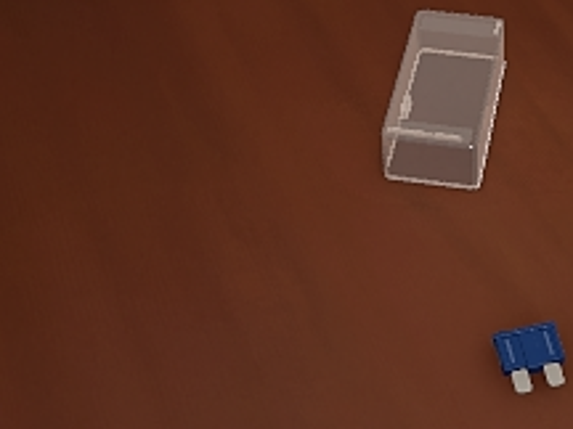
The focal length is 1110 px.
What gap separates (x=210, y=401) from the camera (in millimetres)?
326

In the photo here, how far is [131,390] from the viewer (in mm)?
332

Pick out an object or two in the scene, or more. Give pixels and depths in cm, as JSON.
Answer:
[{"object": "clear plastic fuse box cover", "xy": [454, 107], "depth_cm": 35.5}, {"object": "blue fuse", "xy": [518, 342], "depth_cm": 31.8}]

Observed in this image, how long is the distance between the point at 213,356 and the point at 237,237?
1.71 inches

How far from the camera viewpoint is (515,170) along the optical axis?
14.27 inches

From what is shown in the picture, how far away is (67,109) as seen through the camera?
0.406 meters

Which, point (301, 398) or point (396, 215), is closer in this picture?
point (301, 398)

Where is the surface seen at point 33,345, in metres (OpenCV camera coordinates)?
(-0.074, 0.039, 0.347)

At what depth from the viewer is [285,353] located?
0.332m

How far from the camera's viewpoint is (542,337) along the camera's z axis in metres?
0.318

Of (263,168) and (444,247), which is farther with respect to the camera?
(263,168)

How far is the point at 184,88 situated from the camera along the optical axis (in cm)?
40.5

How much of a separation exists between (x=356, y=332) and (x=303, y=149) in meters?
0.076

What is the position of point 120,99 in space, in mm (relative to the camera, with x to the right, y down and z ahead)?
(-58, -41, 406)

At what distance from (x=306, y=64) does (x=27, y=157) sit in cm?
10.1

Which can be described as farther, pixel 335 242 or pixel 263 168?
pixel 263 168

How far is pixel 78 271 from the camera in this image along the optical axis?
0.361 meters

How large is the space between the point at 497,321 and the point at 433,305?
0.066 ft
